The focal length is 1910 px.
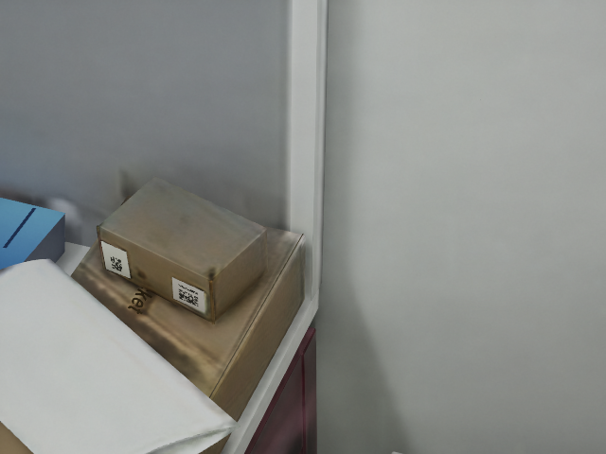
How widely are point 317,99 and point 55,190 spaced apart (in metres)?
0.31

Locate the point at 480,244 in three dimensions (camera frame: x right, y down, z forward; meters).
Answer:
(0.165, 0.016, 1.776)

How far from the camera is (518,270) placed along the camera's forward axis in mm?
1780

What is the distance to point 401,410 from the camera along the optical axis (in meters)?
1.94

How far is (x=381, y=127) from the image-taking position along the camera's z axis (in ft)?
5.68

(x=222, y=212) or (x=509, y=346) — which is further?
(x=509, y=346)

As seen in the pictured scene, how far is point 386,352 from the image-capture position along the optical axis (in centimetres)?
189.8

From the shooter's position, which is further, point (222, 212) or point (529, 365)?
point (529, 365)

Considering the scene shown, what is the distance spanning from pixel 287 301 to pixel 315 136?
0.533ft

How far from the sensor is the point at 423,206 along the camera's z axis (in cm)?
177.1

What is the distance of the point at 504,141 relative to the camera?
1696 mm

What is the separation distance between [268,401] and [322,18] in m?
0.36

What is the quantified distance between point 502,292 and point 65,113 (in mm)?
444

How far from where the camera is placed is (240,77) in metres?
1.69

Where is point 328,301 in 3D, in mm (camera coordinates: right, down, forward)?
(25, 73, 1882)

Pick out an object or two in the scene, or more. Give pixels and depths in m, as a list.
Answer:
- small brown cardboard box [187, 229]: 1.696 m

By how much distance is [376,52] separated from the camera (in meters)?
1.68

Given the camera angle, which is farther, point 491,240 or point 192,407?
point 491,240
